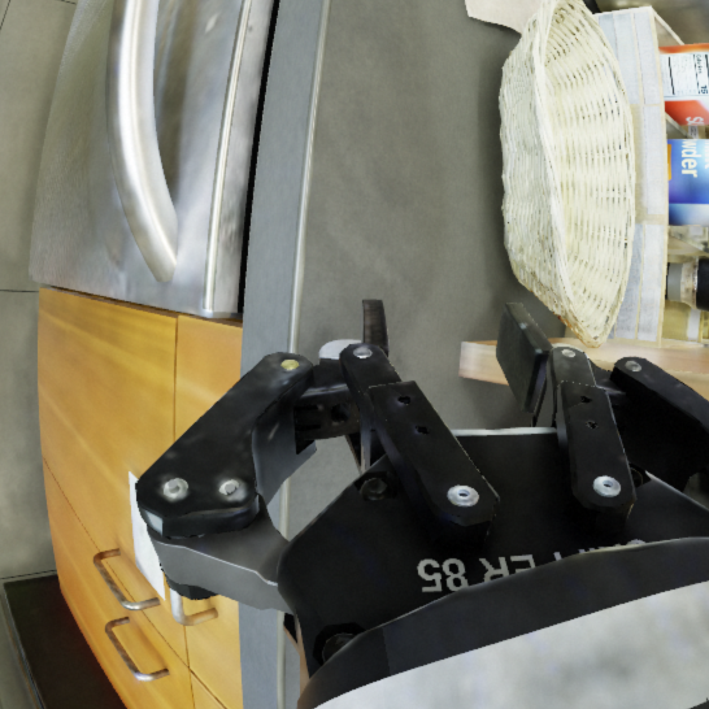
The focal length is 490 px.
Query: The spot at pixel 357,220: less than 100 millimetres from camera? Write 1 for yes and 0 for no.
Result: 0
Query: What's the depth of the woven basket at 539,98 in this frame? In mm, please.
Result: 212 millimetres
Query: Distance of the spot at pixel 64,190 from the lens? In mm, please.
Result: 470 millimetres
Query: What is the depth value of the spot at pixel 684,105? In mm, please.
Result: 312 millimetres
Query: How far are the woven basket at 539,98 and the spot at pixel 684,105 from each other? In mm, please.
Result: 225 millimetres
